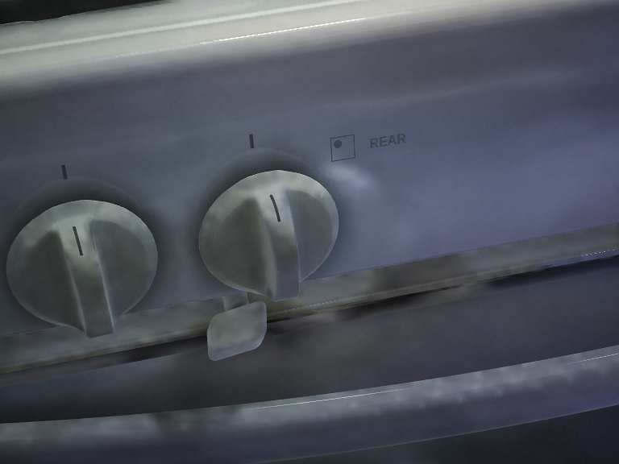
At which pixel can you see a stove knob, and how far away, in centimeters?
[84, 282], 48.4 centimeters

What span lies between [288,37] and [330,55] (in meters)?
0.018

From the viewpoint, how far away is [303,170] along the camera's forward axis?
0.520 meters

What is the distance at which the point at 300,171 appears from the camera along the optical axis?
0.519 metres

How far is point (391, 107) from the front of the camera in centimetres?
51.6

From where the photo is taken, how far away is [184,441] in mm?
548

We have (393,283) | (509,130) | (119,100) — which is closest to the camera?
(119,100)

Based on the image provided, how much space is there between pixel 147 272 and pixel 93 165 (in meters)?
0.047

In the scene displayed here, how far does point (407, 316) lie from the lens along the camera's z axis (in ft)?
1.926

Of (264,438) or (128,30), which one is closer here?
(128,30)

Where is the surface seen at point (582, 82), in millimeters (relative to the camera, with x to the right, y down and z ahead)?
(111, -61, 531)

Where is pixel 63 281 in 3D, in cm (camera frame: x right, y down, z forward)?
(-9.4, 1.9, 49.9)

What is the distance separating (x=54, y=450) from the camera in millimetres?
544

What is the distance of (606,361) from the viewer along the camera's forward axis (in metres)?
0.569

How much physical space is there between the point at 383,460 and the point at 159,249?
19.6 centimetres

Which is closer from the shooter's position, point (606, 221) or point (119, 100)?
point (119, 100)

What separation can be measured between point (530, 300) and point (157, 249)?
183 millimetres

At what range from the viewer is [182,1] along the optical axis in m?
0.516
